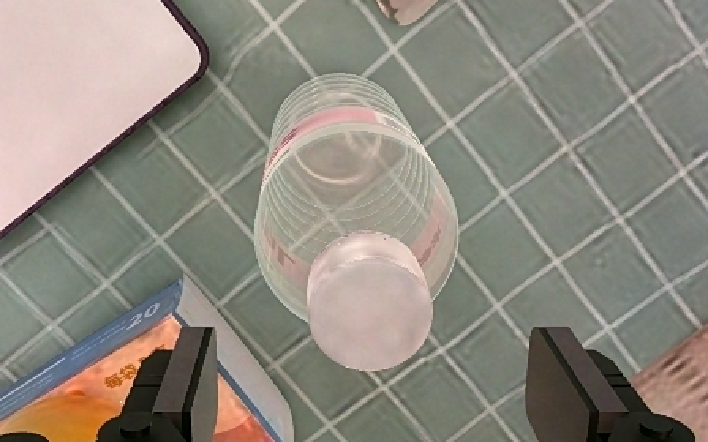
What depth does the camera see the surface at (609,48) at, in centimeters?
about 41.2 centimeters

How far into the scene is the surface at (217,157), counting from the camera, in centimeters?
about 41.8 centimeters

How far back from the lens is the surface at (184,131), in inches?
about 16.3 inches

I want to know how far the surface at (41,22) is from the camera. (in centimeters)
about 38.7 centimeters

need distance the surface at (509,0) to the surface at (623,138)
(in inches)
about 3.6 inches

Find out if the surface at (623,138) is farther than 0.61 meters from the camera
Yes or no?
no

